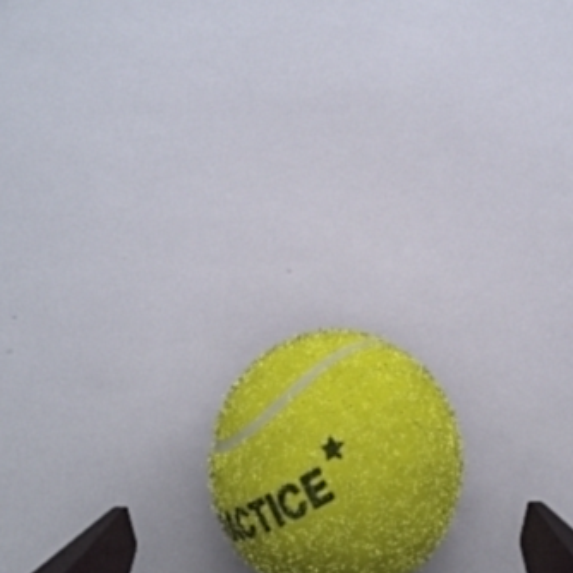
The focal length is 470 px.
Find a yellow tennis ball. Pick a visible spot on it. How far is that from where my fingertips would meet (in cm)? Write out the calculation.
Where the fingertips would meet: pixel (325, 523), depth ≈ 10.8 cm
Yellow tennis ball: pixel (373, 501), depth ≈ 9.6 cm
Forward = object depth − fingertip depth = 9.6 − 10.8 = -1.2 cm
Right of the fingertips ≈ 1.0 cm
Down from the fingertips ≈ -1.1 cm
Straight-line distance = √(forward² + right² + down²) = √((-1.2)² + 1.0² + (-1.1)²) = 1.9 cm
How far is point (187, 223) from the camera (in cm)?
21.2
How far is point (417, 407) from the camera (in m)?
0.11
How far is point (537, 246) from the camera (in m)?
0.20
